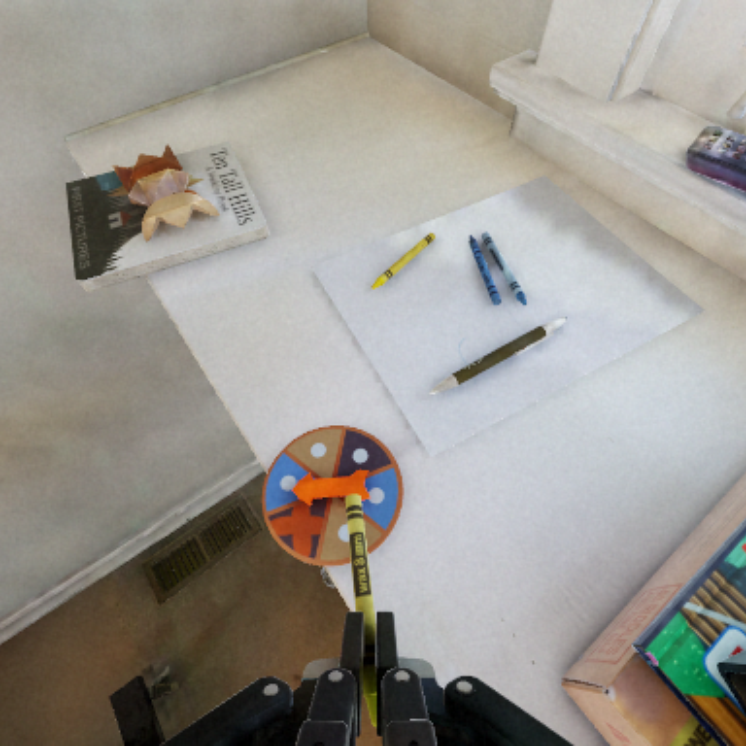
### Verify: TCP axis passes within 5 cm of the cardboard game box @ [603, 696].
(A) No
(B) Yes
A

### What left-right shift would put the TCP in line with the white paper sheet @ [445, 337]?
(A) left: 6.2 cm
(B) right: 6.2 cm
B

### how do i move the hand so it points straight at the pen @ [544, 329], left/right and up/down
(A) left: 14.2 cm, up: 14.9 cm
(B) right: 14.2 cm, up: 14.9 cm
(C) right: 14.2 cm, down: 14.9 cm
(D) left: 14.2 cm, down: 14.9 cm
B

### What's the approach-axis offset to the white paper sheet @ [445, 337] from the fingertips?
(A) 18.6 cm
(B) 8.5 cm
A

